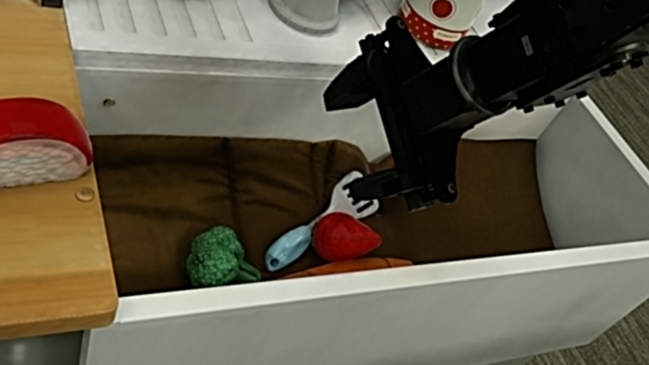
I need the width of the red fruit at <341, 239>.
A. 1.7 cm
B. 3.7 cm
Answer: B
